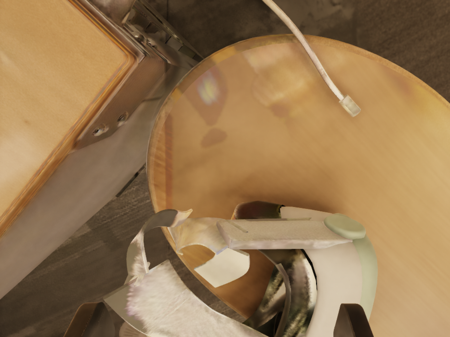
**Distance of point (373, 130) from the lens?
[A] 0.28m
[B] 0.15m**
A

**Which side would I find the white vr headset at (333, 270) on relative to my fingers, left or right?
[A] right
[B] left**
A

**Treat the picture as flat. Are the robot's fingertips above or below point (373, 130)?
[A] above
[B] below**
B

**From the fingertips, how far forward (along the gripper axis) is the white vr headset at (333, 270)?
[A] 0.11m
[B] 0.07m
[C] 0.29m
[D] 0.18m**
B

